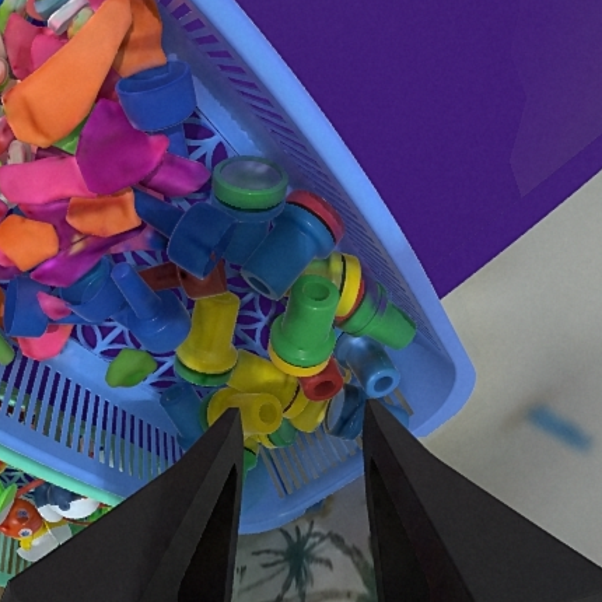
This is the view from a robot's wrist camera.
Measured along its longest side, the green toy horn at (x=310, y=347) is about 1.4in.
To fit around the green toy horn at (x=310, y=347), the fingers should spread 0.8in.
